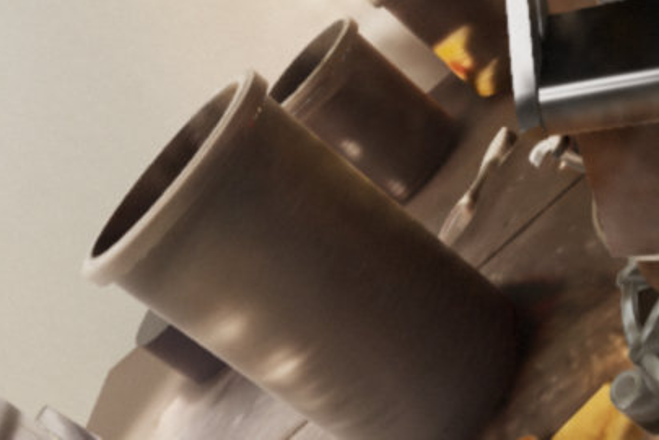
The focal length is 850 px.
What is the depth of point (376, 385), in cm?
38.6
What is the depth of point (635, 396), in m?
0.257
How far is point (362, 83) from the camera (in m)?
0.633
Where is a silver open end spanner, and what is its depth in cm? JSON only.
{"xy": [555, 144], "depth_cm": 50.4}
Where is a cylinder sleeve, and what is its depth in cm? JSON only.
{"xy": [345, 325], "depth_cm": 37.6}
